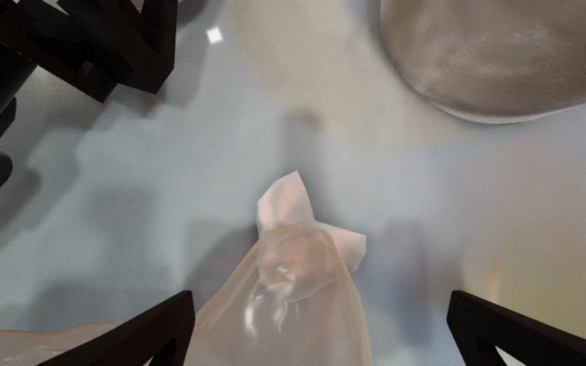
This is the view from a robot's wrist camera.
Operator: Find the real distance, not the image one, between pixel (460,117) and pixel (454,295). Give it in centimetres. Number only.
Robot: 12.9
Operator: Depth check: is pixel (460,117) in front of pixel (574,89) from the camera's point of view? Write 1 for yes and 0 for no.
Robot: 0
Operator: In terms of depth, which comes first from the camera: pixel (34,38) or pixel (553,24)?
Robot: pixel (553,24)
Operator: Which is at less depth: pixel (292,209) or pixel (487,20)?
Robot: pixel (487,20)
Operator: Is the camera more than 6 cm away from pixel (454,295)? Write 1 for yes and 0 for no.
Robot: 1
